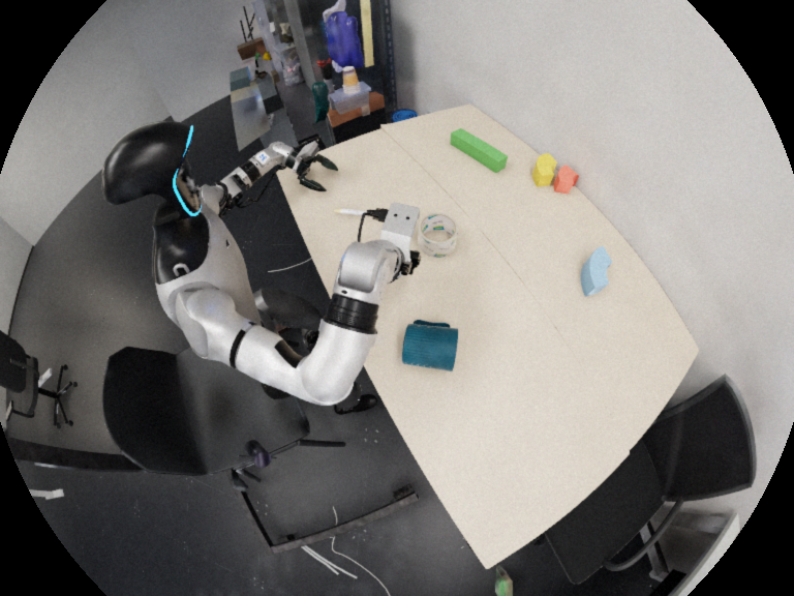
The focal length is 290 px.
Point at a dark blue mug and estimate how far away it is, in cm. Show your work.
Pixel: (427, 337)
Edge pixels: (403, 340), (456, 348)
Apparent span = sqrt((456 - 403)^2 + (348 - 340)^2) = 54 px
True span ≈ 9.3 cm
Depth = focal length * true span / apparent span = 290 * 9.3 / 54 = 49.9 cm
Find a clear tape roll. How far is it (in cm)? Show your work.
Pixel: (448, 246)
Edge pixels: (418, 235), (456, 235)
Apparent span = 456 - 418 = 38 px
True span ≈ 8.3 cm
Depth = focal length * true span / apparent span = 290 * 8.3 / 38 = 63.3 cm
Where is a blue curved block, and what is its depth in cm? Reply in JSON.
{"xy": [599, 264], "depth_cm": 56.3}
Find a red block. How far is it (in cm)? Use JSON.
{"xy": [571, 178], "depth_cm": 69.1}
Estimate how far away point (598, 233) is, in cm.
66.2
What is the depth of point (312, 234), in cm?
70.2
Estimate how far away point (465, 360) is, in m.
0.546
